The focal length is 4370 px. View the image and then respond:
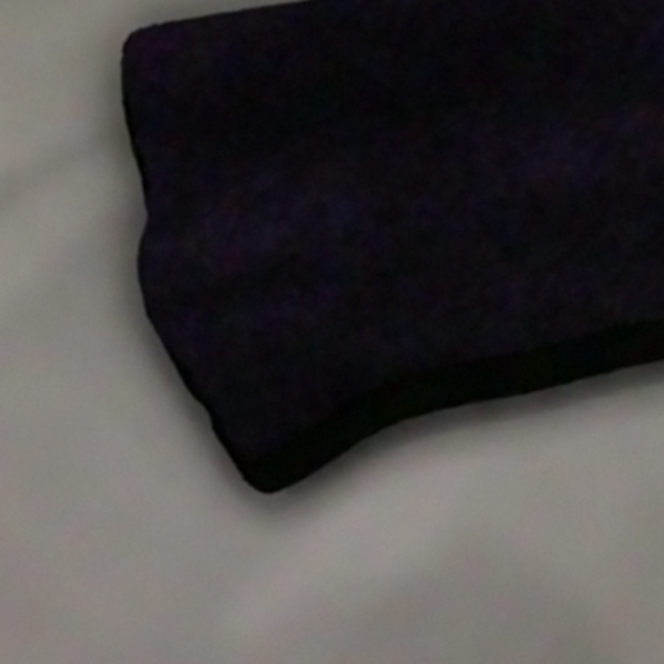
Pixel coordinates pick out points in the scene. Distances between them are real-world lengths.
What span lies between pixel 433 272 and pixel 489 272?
0.033 feet

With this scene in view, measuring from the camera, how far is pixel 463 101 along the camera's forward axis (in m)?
0.779

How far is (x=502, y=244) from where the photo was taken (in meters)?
0.774

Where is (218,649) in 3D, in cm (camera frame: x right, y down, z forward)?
(-2.0, 5.6, 76.5)

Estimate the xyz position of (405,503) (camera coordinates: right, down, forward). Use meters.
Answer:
(0.013, 0.030, 0.773)

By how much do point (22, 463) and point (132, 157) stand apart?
61mm

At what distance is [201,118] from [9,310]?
0.049 m

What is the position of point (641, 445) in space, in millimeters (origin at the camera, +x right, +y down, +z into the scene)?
(55, 20, 776)

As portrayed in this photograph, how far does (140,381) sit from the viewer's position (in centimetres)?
78.0

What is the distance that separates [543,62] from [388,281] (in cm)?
4.9

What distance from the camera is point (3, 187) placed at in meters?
0.792

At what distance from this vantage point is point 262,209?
0.772m

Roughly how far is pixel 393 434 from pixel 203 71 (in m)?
0.074

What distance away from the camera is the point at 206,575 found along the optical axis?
2.522ft

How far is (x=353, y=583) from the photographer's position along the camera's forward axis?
0.768m

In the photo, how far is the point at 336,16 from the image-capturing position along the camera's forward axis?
786mm

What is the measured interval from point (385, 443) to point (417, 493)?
0.011 meters

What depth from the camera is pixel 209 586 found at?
2.520 ft
